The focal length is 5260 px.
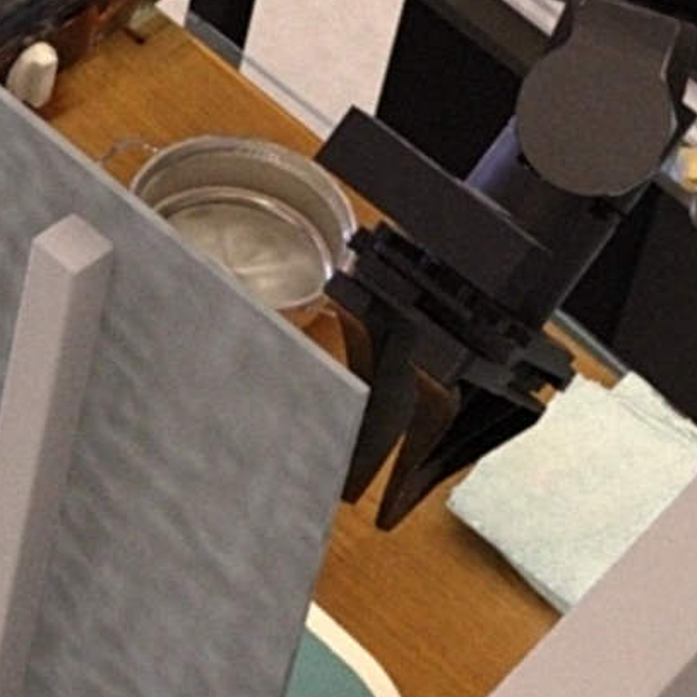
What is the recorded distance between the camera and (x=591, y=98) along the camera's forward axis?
1.909m

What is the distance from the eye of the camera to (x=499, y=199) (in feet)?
6.498

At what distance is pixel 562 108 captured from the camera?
1.910 metres

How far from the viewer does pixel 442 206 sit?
191.3 centimetres

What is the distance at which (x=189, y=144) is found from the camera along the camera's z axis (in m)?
2.225

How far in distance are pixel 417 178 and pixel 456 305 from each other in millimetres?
61

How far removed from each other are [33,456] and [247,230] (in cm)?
51.9

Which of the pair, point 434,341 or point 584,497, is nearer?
point 434,341

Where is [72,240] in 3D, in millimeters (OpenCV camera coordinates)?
(-88, -34, 1672)

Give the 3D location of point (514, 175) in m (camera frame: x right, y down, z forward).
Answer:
(0.063, -0.065, 1.980)

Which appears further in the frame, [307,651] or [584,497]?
[584,497]

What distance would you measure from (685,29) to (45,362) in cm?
35.6

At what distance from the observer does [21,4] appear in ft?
7.363

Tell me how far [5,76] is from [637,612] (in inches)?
24.70

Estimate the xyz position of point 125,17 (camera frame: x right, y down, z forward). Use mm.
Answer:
(-97, -145, 2305)

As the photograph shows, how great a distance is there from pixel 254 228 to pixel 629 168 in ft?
1.186

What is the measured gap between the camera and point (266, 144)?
2.232 meters

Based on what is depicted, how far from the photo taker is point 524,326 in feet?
6.511

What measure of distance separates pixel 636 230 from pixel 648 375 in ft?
0.504

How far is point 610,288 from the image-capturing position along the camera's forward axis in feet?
8.549
